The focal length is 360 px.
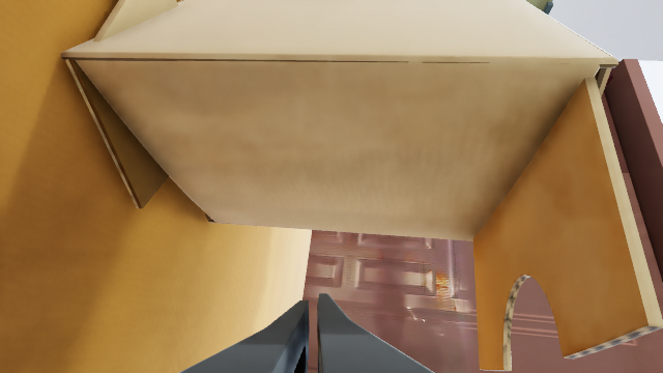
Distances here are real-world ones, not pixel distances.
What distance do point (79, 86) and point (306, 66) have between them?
66 millimetres

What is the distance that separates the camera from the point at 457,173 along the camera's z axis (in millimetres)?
122

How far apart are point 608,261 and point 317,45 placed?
82 mm

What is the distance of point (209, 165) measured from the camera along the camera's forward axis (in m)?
0.14

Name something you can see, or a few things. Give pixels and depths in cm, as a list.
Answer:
- brown cardboard box [292,143]: 11.8 cm

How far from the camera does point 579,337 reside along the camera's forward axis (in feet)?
0.25

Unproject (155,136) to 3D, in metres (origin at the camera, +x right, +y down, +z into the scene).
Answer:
(-0.060, -0.017, 0.122)

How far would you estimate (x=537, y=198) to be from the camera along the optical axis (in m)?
0.10

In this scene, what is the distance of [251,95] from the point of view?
102 mm

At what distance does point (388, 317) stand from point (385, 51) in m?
1.58

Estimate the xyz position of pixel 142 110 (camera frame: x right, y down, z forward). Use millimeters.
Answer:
(-59, -24, 112)

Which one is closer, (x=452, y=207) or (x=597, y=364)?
(x=452, y=207)

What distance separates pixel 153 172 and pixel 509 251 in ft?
0.43

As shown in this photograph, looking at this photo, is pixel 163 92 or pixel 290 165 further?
pixel 290 165

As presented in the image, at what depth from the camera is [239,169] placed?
0.443 feet

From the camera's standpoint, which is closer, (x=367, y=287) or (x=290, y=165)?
(x=290, y=165)

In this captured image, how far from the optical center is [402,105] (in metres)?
0.10

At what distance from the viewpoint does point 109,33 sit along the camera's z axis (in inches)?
4.22
